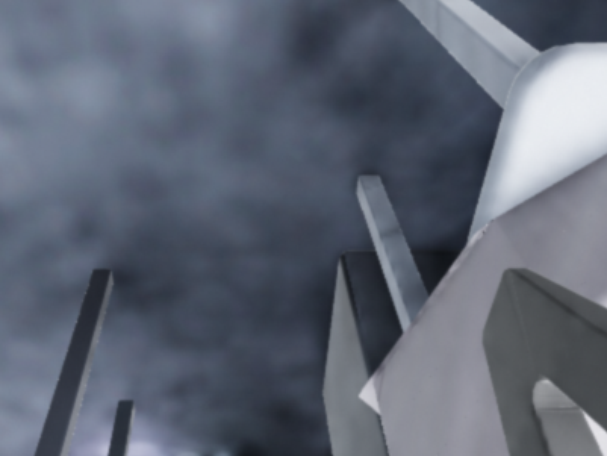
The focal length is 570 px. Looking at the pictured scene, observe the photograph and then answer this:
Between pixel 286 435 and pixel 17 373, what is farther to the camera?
pixel 286 435

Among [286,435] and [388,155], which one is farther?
[286,435]

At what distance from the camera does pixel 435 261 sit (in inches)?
35.74

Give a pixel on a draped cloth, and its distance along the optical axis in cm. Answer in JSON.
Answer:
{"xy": [585, 190], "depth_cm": 35.3}

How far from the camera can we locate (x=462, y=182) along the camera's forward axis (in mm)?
869

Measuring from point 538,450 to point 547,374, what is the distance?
0.010 meters

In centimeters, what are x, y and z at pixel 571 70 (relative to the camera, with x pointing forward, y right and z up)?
(32.8, 14.5, 8.6)

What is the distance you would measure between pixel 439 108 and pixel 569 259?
50.2 cm

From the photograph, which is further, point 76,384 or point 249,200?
point 249,200

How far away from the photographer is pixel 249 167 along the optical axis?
0.816 metres

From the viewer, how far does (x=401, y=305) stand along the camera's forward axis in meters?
0.631

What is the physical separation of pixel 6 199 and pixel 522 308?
0.865 metres

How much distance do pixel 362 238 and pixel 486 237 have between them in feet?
1.735

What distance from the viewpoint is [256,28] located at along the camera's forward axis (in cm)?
70.5

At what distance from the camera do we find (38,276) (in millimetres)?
891

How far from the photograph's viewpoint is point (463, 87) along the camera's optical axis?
78.2cm

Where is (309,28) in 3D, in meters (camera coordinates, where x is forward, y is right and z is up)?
(0.712, 0.007, 0.248)

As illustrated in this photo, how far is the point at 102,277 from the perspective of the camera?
875 millimetres
